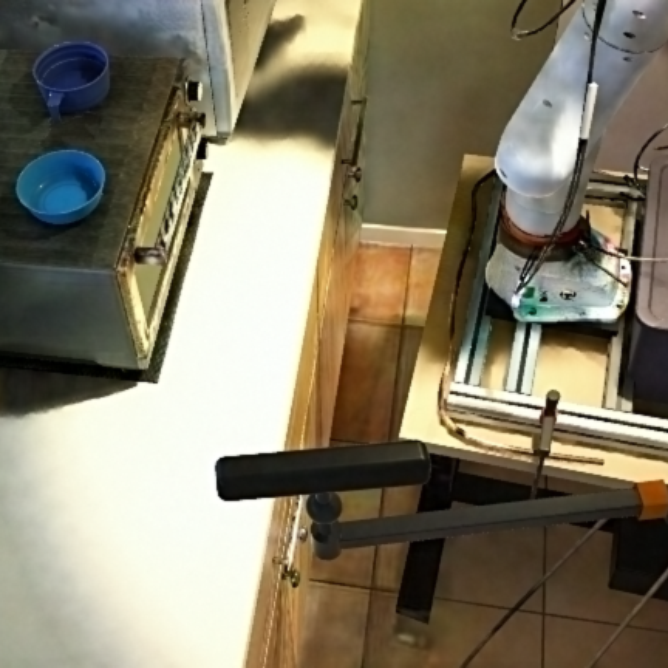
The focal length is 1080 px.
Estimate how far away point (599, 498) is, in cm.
95.5
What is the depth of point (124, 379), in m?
1.579
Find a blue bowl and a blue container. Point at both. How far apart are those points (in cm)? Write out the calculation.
Blue bowl: pixel (61, 177), depth ≈ 146.8 cm
Blue container: pixel (82, 70), depth ≈ 157.6 cm
Offset across the image ≈ 17.2 cm
Depth offset = 157.6 − 146.8 = 10.8 cm
Total distance = √(offset across the image² + depth offset²) = √(17.2² + 10.8²) = 20.3 cm
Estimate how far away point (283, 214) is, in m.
1.744
